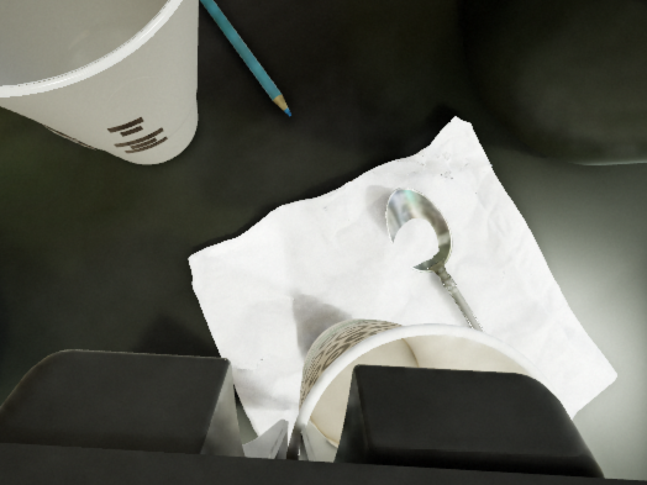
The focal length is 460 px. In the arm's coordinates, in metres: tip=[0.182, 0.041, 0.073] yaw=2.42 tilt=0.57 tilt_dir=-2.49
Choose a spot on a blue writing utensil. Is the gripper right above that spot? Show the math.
Blue writing utensil: at (247, 59)
Where the gripper would land: (272, 354)
Error right in the picture ≈ -0.026 m
Error up in the picture ≈ 0.176 m
Picture right, in the arm's axes = (cos(yaw), sin(yaw)) = (cos(2.42), sin(2.42)) = (-0.751, 0.661)
Picture up, in the arm's axes = (-sin(yaw), cos(yaw)) = (-0.661, -0.751)
Move = error right × picture right + error up × picture up = -0.026 × (-0.751, 0.661) + 0.176 × (-0.661, -0.751) = (-0.097, -0.149) m
New position = tip + move = (0.182, 0.041) + (-0.097, -0.149) = (0.085, -0.108) m
Distance to move = √((-0.097)² + (-0.149)²) = 0.178 m
Lined up (within 0.02 m)? 0.178 ≥ 0.02, so no
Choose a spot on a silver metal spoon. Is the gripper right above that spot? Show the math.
Silver metal spoon: at (413, 204)
Where the gripper would land: (272, 354)
Error right in the picture ≈ 0.078 m
Error up in the picture ≈ 0.090 m
Picture right, in the arm's axes = (cos(yaw), sin(yaw)) = (cos(2.42), sin(2.42)) = (-0.751, 0.661)
Picture up, in the arm's axes = (-sin(yaw), cos(yaw)) = (-0.661, -0.751)
Move = error right × picture right + error up × picture up = 0.078 × (-0.751, 0.661) + 0.090 × (-0.661, -0.751) = (-0.118, -0.016) m
New position = tip + move = (0.182, 0.041) + (-0.118, -0.016) = (0.064, 0.025) m
Distance to move = √((-0.118)² + (-0.016)²) = 0.119 m
Lined up (within 0.02 m)? 0.119 ≥ 0.02, so no
